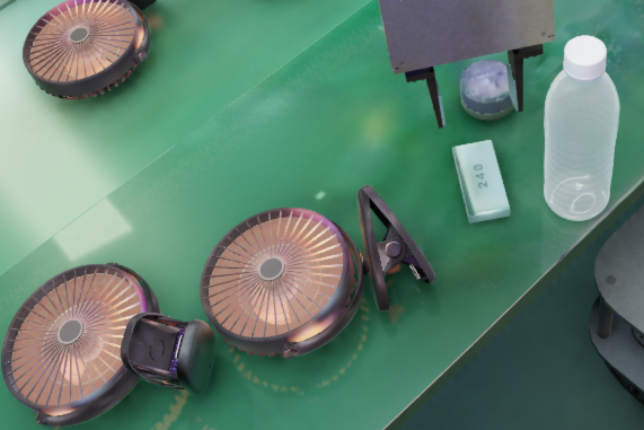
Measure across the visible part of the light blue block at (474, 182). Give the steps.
True span: about 4.4 cm
Edges: (460, 186), (501, 176)
Span in pixels = sqrt((501 - 460)^2 + (186 - 176)^2) = 42 px
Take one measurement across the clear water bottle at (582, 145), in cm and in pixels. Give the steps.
True span: about 6.3 cm
Edges: (544, 144), (614, 146)
Span in pixels = sqrt((614 - 544)^2 + (146 - 144)^2) = 70 px
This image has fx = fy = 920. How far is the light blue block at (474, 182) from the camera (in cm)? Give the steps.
Distance = focal length * true span / span in pixels = 920 * 4.4 / 42 = 96.4 cm
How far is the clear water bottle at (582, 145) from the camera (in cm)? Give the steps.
Distance = focal length * true span / span in pixels = 920 * 6.3 / 70 = 82.8 cm
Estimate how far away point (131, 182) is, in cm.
105.1
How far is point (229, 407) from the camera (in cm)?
86.8
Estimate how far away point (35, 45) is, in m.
1.132
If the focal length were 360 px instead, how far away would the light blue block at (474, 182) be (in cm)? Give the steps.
Distance = focal length * true span / span in pixels = 360 * 4.4 / 42 = 37.7 cm
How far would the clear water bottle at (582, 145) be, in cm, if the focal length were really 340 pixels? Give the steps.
Distance = focal length * true span / span in pixels = 340 * 6.3 / 70 = 30.6 cm
